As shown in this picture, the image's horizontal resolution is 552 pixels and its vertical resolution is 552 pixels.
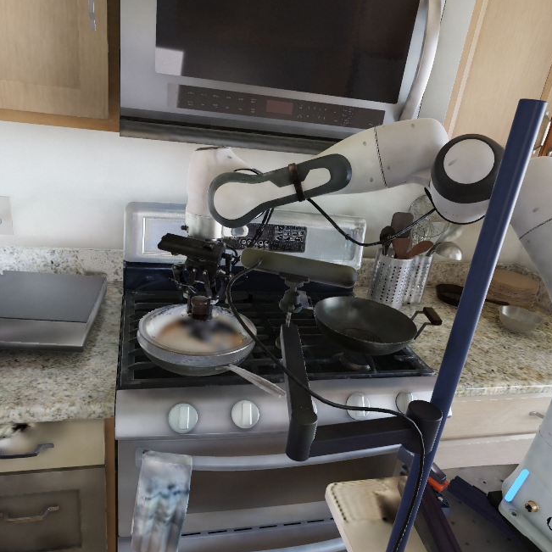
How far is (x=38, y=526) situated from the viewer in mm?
991

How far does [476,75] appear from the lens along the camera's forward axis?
1209 mm

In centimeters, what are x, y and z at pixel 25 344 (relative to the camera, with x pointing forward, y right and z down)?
(100.0, -56.3, 15.5)

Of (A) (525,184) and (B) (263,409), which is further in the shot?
(B) (263,409)

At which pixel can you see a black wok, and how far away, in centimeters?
(340, 326), 127.8 centimeters

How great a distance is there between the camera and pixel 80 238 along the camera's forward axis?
1.405 m

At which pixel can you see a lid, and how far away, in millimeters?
[181,326], 969 millimeters

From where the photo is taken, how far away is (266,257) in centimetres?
67.2

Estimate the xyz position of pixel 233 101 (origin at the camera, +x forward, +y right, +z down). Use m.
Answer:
(0.997, -0.092, -0.375)

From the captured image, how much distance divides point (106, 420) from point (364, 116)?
2.927 feet

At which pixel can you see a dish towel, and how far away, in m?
(167,489), 0.884 m

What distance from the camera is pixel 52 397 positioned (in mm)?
891

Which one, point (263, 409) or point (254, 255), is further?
point (263, 409)

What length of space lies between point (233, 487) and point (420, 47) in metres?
1.068

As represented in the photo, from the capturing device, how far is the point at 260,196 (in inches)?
31.43

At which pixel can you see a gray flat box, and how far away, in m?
(13, 320), 1.044 m

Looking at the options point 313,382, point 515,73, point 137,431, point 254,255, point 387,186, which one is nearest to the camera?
point 254,255

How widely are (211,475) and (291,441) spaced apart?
21.66 inches

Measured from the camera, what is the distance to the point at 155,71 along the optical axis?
36.83 inches

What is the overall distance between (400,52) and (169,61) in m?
0.512

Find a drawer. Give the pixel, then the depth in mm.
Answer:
[27, 535], 993 mm

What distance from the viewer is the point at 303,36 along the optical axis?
3.238 feet
